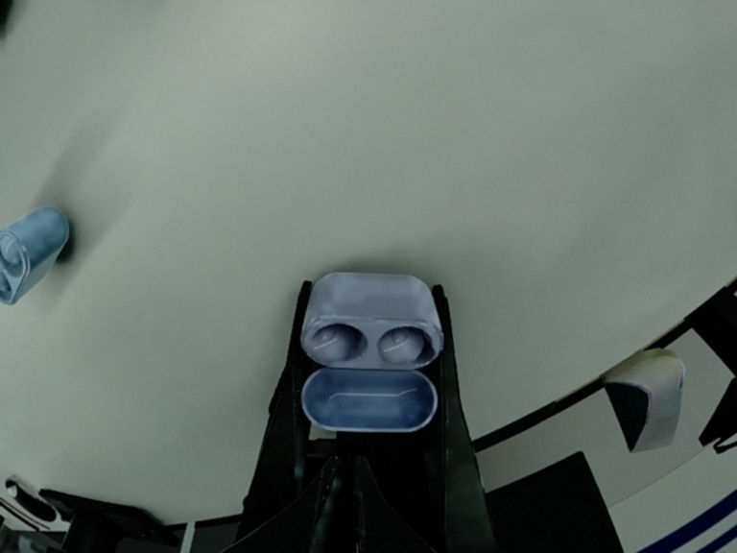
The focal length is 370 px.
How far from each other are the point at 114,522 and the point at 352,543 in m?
0.365

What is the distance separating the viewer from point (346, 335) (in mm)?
114

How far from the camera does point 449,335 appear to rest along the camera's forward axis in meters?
0.124

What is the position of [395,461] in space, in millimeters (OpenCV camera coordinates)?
(12, 84, 153)

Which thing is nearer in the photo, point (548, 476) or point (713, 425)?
point (713, 425)

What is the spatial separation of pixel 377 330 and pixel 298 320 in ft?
0.098

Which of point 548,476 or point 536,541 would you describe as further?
point 548,476

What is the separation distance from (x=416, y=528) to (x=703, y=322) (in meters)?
0.456

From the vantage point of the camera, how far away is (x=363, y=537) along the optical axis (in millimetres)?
55

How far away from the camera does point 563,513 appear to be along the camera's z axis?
1.722 feet

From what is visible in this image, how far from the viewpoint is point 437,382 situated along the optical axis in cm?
12.6

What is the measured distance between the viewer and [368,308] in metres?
0.113

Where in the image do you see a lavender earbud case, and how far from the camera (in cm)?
(356, 395), 12.9 cm

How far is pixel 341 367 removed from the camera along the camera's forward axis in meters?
0.118

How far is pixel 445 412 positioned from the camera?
0.383 ft

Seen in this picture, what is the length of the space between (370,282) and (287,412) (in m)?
0.052

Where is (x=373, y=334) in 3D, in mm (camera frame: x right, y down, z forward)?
(2, 18, 111)

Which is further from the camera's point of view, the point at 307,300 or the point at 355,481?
the point at 307,300
